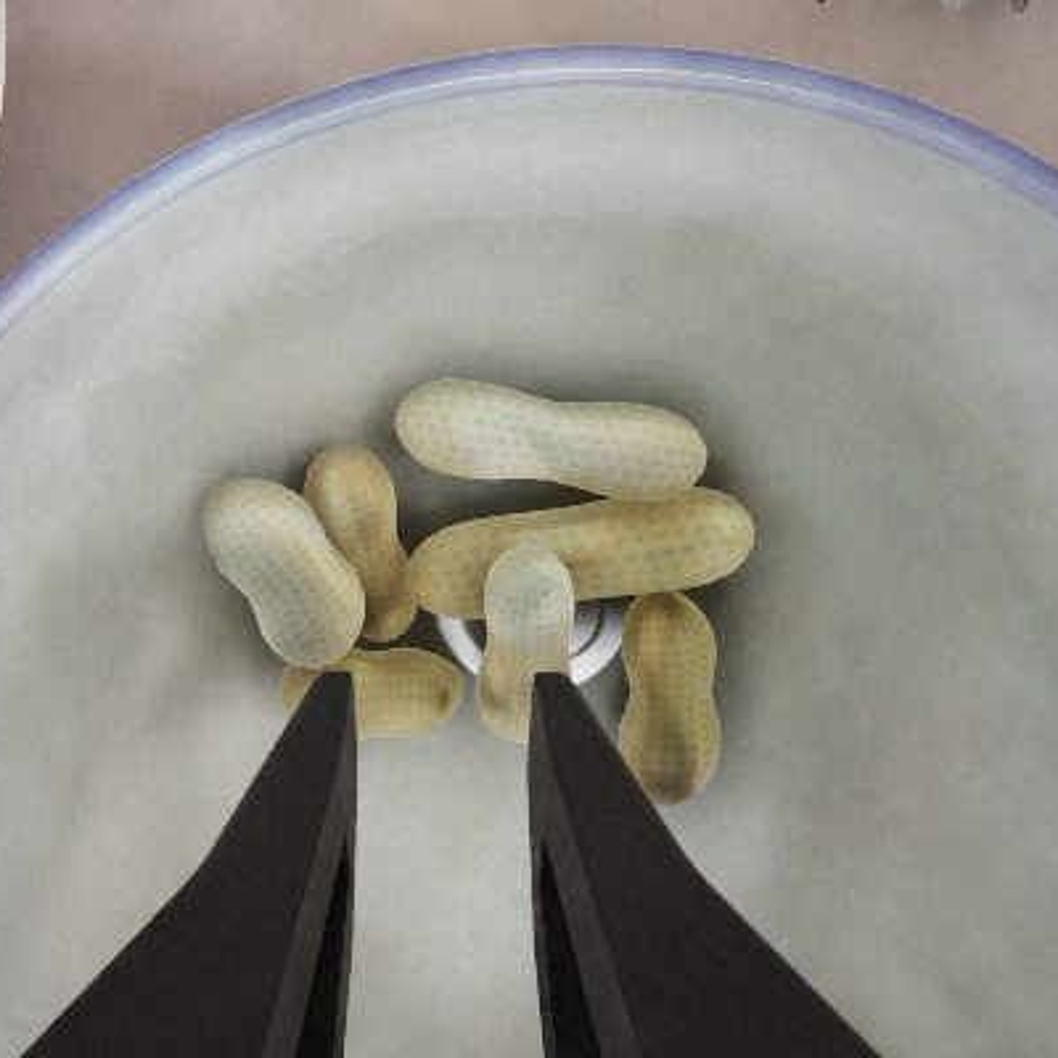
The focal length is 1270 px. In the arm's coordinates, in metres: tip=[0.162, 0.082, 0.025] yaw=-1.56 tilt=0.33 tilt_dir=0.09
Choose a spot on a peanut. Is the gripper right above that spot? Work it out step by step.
Peanut: at (519, 641)
Going straight down, the gripper lands at: (447, 574)
Error right in the picture ≈ 0.009 m
Error up in the picture ≈ -0.003 m
Picture right, in the arm's axes = (cos(yaw), sin(yaw)) = (cos(-1.56), sin(-1.56)) = (0.011, -1.000)
Picture up, in the arm's axes = (-sin(yaw), cos(yaw)) = (1.000, 0.011)
Move = error right × picture right + error up × picture up = 0.009 × (0.011, -1.000) + (-0.003) × (1.000, 0.011) = (-0.003, -0.009) m
New position = tip + move = (0.162, 0.082) + (-0.003, -0.009) = (0.159, 0.073) m
Distance to move = √((-0.003)² + (-0.009)²) = 0.009 m
Lined up (within 0.02 m)? 0.009 < 0.02, so yes
